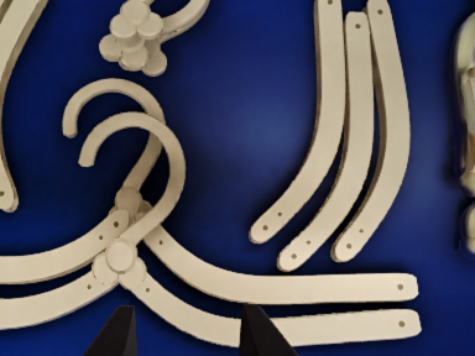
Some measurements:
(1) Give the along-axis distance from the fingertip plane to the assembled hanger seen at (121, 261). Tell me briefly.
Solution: About 4.4 in.
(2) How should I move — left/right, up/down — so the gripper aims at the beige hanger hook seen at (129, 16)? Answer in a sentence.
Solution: Correction is 1.0 in left and 0.5 in up.
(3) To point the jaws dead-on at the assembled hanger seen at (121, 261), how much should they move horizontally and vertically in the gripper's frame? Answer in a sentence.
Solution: You'd move 1.1 in left and 2.9 in down.
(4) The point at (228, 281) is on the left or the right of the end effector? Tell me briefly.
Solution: Right.
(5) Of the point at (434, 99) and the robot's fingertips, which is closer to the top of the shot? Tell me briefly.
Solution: The point at (434, 99) is nearer the top of the shot than the robot's fingertips.
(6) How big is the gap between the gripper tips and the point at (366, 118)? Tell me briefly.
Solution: My estimate: 7.1 in.
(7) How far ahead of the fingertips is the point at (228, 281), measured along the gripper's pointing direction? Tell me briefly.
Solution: 4.3 in or so.
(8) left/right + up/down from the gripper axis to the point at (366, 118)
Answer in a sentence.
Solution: Go 3.2 in right and 1.1 in down.
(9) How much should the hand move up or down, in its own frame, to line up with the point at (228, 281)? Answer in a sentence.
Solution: The gripper should go 3.2 in down.
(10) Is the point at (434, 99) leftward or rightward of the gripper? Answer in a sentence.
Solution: Pretty sure it's right.
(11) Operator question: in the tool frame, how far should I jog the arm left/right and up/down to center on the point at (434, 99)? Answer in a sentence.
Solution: You'd move 4.7 in right and 1.1 in down.
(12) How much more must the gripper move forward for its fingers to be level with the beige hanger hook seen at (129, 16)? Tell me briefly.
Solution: Looks like 7.0 in.
